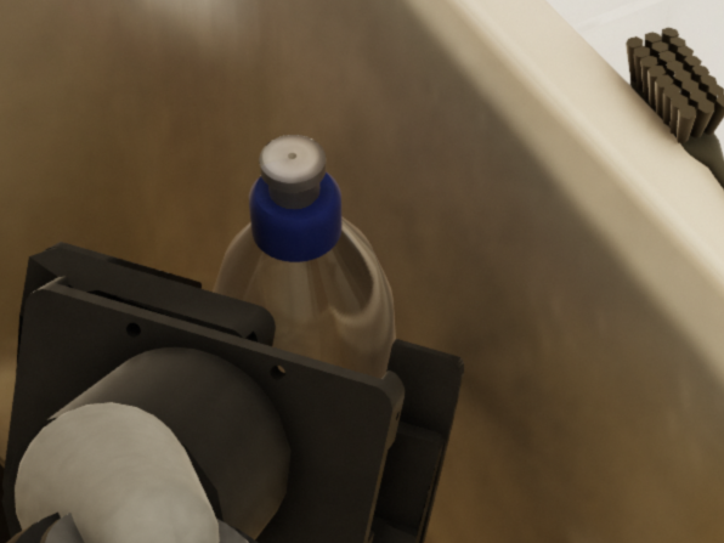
Looking at this photo, is the green toothbrush at (699, 102) farther from the camera than the spot at pixel (163, 21)?
Answer:
no
Which is nearest the camera out of the spot at pixel (119, 516) and the spot at pixel (137, 62)? Use a full sentence.
Answer:
Of the spot at pixel (119, 516) and the spot at pixel (137, 62), nearest the camera position is the spot at pixel (119, 516).
what is distance of the spot at pixel (714, 430) to the camera
Use a full sentence.
Answer:
As far as I can tell, the spot at pixel (714, 430) is 324 mm from the camera.
Distance from camera to the spot at pixel (173, 417): does it exceed 800 mm?
Answer:
no
Distance, the green toothbrush at (699, 102) to the spot at pixel (137, 62)? Use a full sentence.
Answer:
The Euclidean distance from the green toothbrush at (699, 102) to the spot at pixel (137, 62) measures 266 mm.
How far off is the spot at pixel (205, 23) from the spot at pixel (714, 430)? Use a full sentence.
Answer:
Going straight from the spot at pixel (714, 430) to the spot at pixel (205, 23) covers 262 mm.
The spot at pixel (423, 26) is less than 700 mm from camera, true?
Answer:
yes
From the camera, how far is the spot at pixel (205, 23)? Use a full sentence.
Answer:
Along the camera's viewing axis, the spot at pixel (205, 23) is 509 mm out.
